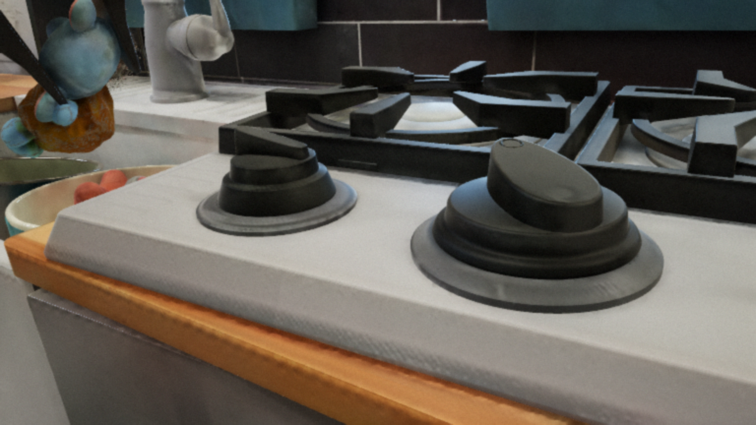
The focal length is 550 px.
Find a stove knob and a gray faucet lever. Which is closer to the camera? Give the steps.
Stove knob: pixel (541, 196), depth ≈ 11.7 cm
Gray faucet lever: pixel (217, 32), depth ≈ 38.6 cm
Comparison: 11.7 < 38.6
Answer: stove knob
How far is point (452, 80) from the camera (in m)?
0.269
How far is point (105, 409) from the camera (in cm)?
18.9
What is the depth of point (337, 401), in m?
0.122
